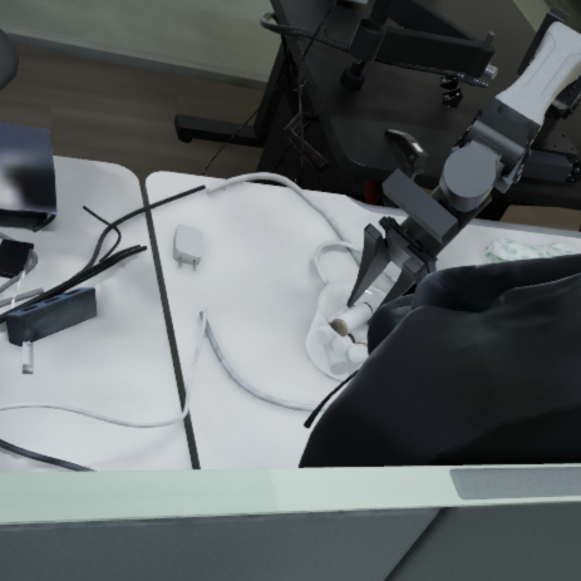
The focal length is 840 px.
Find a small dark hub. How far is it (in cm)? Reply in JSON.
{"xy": [49, 323], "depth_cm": 92.5}
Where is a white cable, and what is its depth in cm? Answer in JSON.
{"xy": [280, 178], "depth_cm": 126.0}
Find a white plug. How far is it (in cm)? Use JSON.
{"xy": [191, 254], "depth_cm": 107.3}
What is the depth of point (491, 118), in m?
0.982
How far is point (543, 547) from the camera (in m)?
0.511
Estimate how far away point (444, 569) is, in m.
0.498
